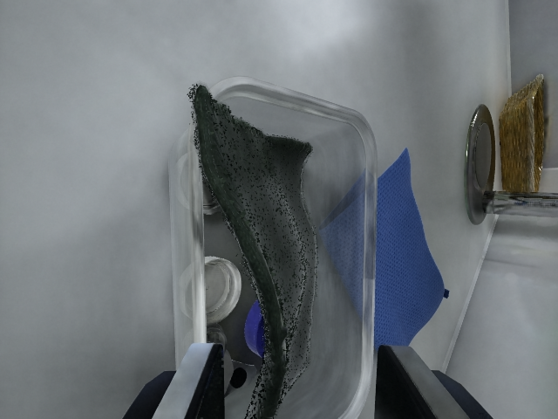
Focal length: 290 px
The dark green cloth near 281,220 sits 11 centimeters from the camera.
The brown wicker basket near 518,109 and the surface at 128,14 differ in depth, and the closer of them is the surface at 128,14.
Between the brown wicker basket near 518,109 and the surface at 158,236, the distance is 74 centimeters.
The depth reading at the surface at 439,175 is 40 centimeters.
